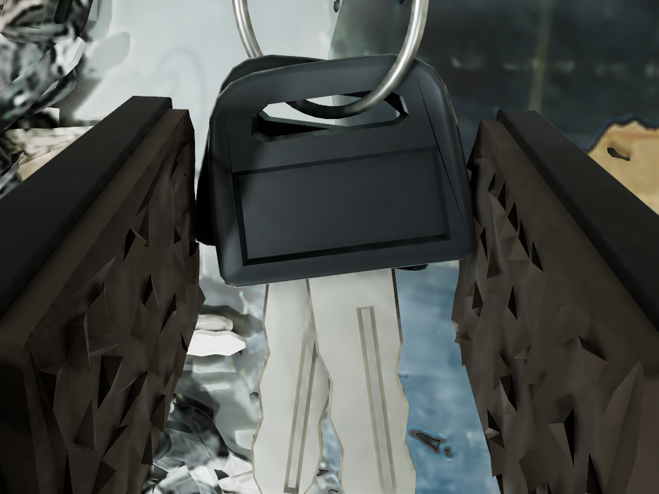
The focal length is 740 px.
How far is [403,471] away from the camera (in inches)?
3.18

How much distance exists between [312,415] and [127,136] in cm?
4.0

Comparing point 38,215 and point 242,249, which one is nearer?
point 38,215

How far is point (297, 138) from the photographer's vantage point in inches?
2.77

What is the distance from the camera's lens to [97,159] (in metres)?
0.057

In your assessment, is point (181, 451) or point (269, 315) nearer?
point (269, 315)

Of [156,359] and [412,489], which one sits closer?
[156,359]

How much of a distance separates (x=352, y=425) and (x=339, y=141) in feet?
0.101

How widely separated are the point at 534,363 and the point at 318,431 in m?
0.041

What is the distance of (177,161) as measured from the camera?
69 millimetres

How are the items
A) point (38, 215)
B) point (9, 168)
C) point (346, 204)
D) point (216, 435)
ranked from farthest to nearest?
point (216, 435)
point (9, 168)
point (346, 204)
point (38, 215)

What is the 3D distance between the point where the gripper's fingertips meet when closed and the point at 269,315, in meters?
0.013

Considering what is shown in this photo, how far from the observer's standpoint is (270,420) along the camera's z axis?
8.6 centimetres

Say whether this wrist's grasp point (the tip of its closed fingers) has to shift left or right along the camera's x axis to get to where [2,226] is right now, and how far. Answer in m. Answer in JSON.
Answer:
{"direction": "left", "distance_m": 0.020}

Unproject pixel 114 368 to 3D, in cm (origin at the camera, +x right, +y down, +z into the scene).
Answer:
(-1.4, 0.8, 4.8)

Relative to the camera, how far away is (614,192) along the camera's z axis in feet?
0.179

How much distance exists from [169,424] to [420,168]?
16.7cm

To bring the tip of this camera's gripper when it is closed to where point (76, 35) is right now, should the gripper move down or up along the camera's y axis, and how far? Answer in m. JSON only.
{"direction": "up", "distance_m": 0.052}

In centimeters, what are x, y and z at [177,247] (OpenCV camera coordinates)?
(-1.4, 0.0, 7.0)

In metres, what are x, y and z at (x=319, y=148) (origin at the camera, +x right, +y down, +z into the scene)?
(-0.001, -0.009, 0.071)

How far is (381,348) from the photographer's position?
0.254 ft

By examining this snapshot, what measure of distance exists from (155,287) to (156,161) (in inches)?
0.41

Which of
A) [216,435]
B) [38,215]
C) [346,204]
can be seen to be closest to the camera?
[38,215]

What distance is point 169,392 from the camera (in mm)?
68

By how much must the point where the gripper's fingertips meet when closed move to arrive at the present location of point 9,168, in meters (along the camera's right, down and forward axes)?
(-0.083, -0.018, 0.111)

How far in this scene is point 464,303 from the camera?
0.257ft
